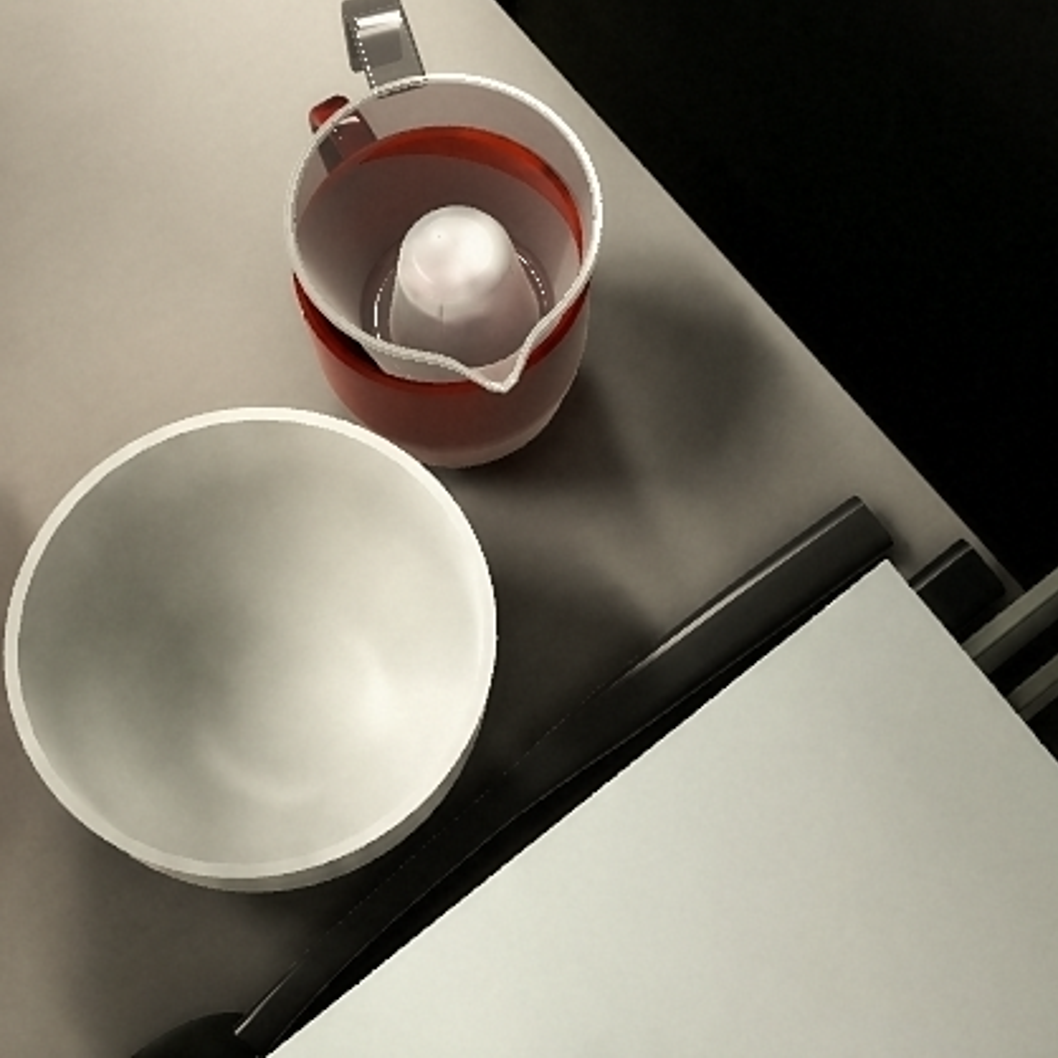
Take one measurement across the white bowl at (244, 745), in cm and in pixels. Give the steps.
Physical size ≈ 13.1 cm
Opposite edges: (250, 408), (250, 890)
Apparent size = 890 - 408 = 482 px
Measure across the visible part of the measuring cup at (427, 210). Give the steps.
Physical size ≈ 8.7 cm
Opposite edges: (318, 127), (563, 313)
Apparent size = sqrt((563 - 318)^2 + (313 - 127)^2) = 308 px
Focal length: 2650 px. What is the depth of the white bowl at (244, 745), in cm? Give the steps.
Depth = focal length * physical size / apparent size = 2650 * 13.1 / 482 = 72.0 cm
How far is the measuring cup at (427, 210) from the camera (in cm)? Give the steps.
Depth = focal length * physical size / apparent size = 2650 * 8.7 / 308 = 74.9 cm
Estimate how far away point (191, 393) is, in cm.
80.1
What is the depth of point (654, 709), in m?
0.752
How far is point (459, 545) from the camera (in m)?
0.715
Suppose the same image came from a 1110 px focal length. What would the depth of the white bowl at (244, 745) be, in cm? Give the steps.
Depth = focal length * physical size / apparent size = 1110 * 13.1 / 482 = 30.2 cm
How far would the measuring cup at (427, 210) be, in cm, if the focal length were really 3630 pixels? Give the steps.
Depth = focal length * physical size / apparent size = 3630 * 8.7 / 308 = 102.5 cm
